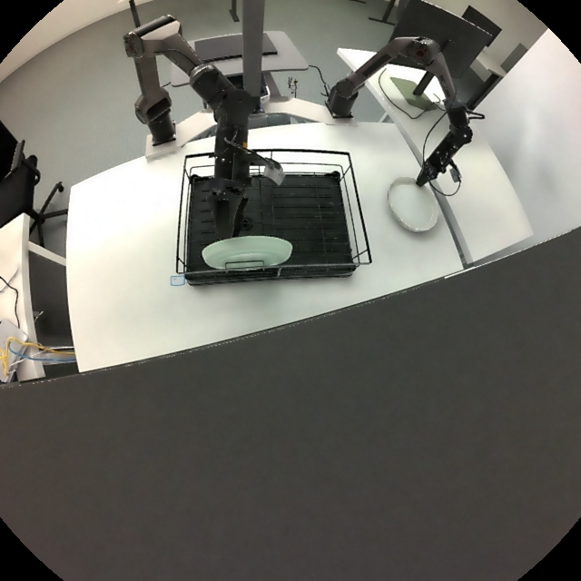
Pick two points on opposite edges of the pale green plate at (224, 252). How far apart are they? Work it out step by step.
Physical span ≈ 17.3 cm
Edges: (202, 254), (292, 248)
Span in the image = √((292 − 202)² + (254 − 248)²) = 90 px
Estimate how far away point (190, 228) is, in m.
0.571
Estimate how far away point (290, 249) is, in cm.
48.8
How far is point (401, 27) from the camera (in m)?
0.478
